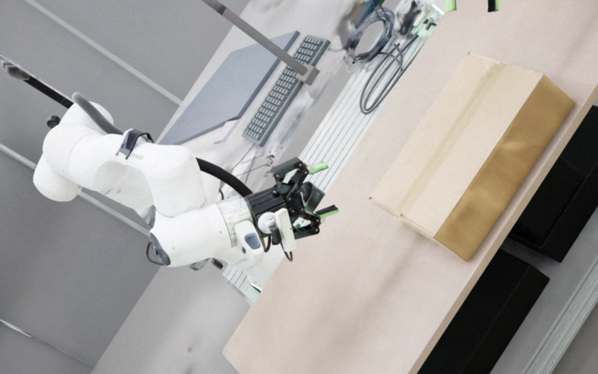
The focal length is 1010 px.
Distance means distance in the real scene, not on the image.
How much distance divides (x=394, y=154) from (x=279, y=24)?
3.765 ft

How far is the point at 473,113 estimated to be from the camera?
188.2 cm

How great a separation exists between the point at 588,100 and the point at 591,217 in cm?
98.3

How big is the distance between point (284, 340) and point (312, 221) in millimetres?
385

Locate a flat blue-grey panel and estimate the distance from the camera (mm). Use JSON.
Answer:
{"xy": [238, 89], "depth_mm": 3164}

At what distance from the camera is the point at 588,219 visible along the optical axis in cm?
273.4

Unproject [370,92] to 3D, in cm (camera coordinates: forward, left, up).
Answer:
(269.0, -19.1, 25.2)

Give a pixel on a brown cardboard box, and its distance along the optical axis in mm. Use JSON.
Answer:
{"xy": [455, 180], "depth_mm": 1825}

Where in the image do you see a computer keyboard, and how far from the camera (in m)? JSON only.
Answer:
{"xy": [256, 126], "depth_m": 2.913}

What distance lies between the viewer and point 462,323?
2.770m

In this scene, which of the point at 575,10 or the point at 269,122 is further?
the point at 269,122

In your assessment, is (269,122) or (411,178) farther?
(269,122)

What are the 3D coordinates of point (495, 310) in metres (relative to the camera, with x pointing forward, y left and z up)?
(2.699, -0.527, -0.331)

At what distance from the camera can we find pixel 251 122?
2.967 meters

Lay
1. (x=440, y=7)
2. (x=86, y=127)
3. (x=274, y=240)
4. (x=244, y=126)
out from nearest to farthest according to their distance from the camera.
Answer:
(x=274, y=240)
(x=86, y=127)
(x=440, y=7)
(x=244, y=126)

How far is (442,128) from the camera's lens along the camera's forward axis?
1.938 m

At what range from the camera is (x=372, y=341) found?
1931 millimetres

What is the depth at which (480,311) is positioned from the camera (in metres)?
2.743

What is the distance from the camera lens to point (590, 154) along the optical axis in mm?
2729

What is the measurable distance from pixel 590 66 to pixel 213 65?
5.965 feet
